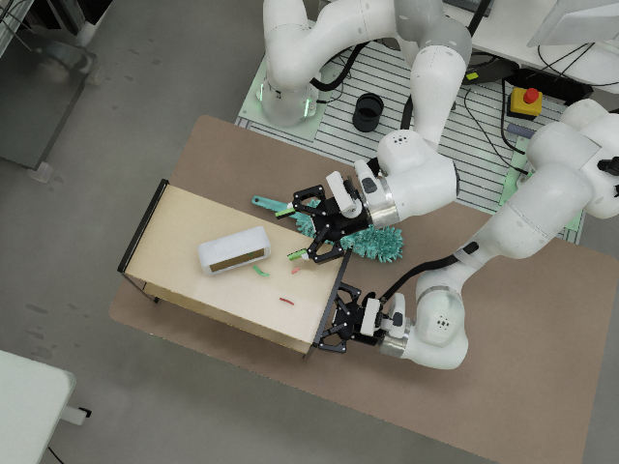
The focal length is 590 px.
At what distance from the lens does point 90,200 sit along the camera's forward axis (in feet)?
7.961

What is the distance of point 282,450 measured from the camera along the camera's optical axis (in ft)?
7.170

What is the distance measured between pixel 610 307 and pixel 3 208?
2225 millimetres

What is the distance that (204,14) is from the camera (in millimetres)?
2715

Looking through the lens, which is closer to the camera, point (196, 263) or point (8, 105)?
point (196, 263)

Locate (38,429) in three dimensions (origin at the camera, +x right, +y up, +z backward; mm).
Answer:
(-636, -463, -1380)

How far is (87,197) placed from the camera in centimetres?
242.9

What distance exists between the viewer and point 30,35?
249.9cm

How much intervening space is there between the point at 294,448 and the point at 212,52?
1724 millimetres

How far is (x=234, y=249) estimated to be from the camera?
1.088 meters

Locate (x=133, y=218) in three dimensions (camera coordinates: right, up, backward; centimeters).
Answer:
(-71.9, 5.4, -241.4)

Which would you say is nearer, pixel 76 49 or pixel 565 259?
pixel 565 259

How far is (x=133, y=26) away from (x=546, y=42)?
182.6 centimetres

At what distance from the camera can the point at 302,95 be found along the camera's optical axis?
1.665 meters

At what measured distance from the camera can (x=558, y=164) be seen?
3.649 feet

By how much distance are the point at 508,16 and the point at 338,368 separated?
1214mm
